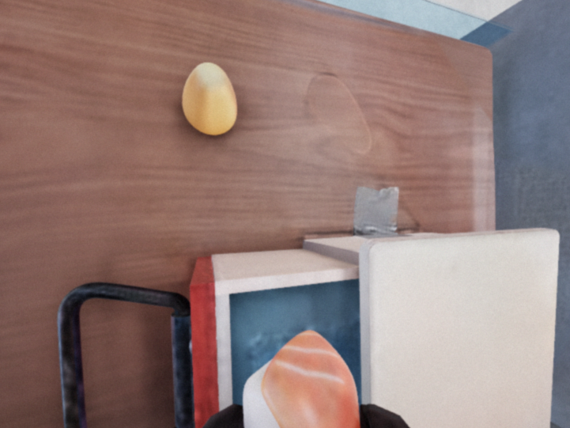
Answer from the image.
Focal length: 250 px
Prompt: Order the egg shaped toy at pixel [213, 96] and the red fronted wooden drawer at pixel [196, 327] by distance to the camera: which is closest? Answer in a sentence.
Response: It's the red fronted wooden drawer.

Prompt: How far does the spot at [456, 225] lie from the point of view of this shot? Answer in a sentence.
Response: I'd say 247mm.

Prompt: If I drew a straight line from the red fronted wooden drawer at pixel [196, 327] to the wooden drawer cabinet at pixel [496, 323], how long would it be? Tell me briefly.
Response: Best guess: 156mm.

Prompt: What depth would a depth sensor at the camera report for the wooden drawer cabinet at pixel [496, 323]? Tell me briefly.
Response: Approximately 124mm.

Prompt: At what distance from the camera does the spot at [349, 205] appear? Answer in a sentence.
Response: I'd estimate 211mm.

Prompt: Can you tell how far the spot at [394, 283] is from the camera? Tell me briefly.
Response: 105mm or so.

Prompt: Can you tell how far the spot at [20, 401] is from the camera? Answer in a sentence.
Response: That's 147mm.

